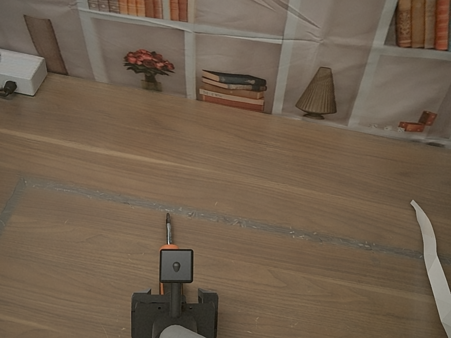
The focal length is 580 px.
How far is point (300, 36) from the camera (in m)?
1.004
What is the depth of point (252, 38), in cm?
101.8
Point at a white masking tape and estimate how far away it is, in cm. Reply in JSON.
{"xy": [429, 242], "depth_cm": 98.4}
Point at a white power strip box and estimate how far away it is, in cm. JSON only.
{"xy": [29, 73], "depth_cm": 111.6}
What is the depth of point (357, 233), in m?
1.004
